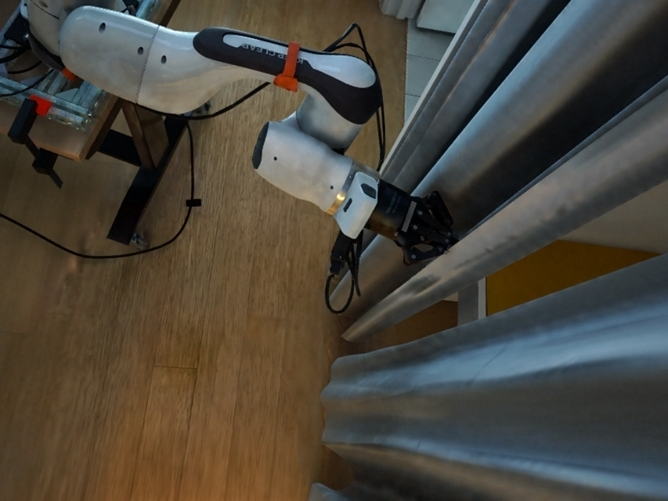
Prompt: Nearer to camera: the spot at (260, 279), or the spot at (119, 485)?
Response: the spot at (119, 485)

Prompt: How far away does the spot at (202, 37) sit from the point where this was shot?
Response: 0.71 m

Prompt: depth of the spot at (330, 285)
Response: 1.96 m

Prompt: Give me the depth of the spot at (189, 364).
Response: 1.81 m

Prompt: Quick one: the spot at (529, 219) nearer the lens than the spot at (193, 423)? True or false?
Response: true

